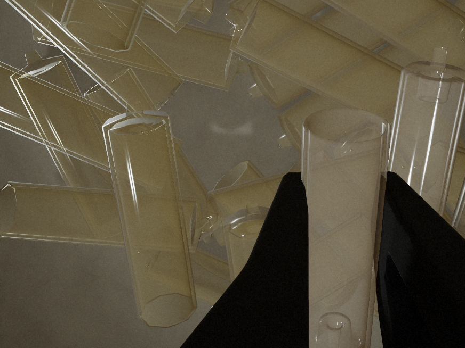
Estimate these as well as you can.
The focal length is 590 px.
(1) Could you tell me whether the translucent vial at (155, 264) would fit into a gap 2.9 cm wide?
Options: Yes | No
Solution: Yes
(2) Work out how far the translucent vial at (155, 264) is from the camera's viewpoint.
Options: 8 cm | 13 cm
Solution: 13 cm
